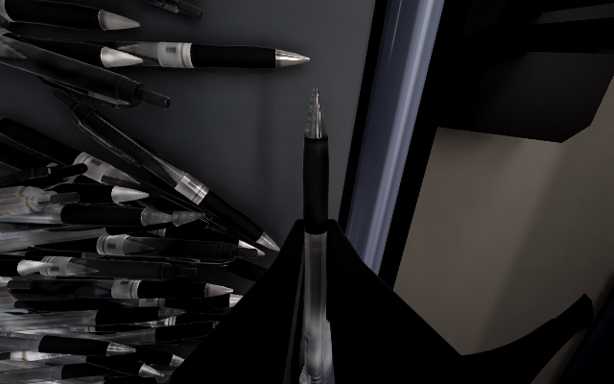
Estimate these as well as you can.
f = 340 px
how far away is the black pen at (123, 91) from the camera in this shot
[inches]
5.1 in.

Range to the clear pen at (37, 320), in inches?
7.6 in.

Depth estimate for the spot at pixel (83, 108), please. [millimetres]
167 mm.

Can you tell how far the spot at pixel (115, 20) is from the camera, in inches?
6.0 in.

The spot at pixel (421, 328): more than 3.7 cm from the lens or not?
Yes.

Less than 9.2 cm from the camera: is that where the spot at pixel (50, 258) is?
No.

